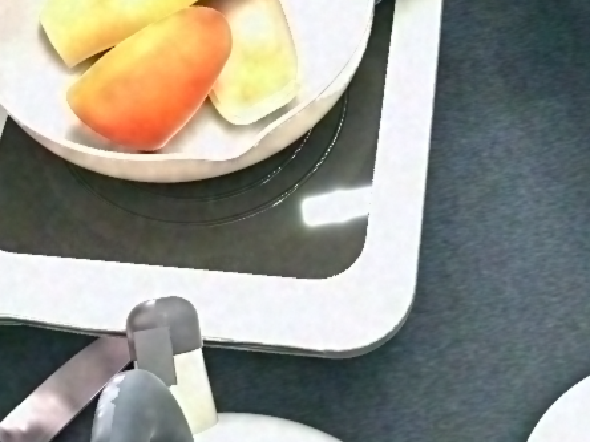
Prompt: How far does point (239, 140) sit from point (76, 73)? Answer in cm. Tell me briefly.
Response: Best guess: 5.7 centimetres.

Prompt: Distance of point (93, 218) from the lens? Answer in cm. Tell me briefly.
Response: Estimated at 30.5 centimetres.

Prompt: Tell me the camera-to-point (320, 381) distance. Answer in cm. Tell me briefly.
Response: Maybe 31.3 centimetres.

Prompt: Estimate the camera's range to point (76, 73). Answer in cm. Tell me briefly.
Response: Point (76, 73) sits about 32.3 centimetres away.

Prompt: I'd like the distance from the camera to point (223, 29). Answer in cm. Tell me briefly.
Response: Close to 29.1 centimetres.

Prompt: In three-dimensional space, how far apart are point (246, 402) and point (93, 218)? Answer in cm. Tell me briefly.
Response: It's about 6.9 centimetres.

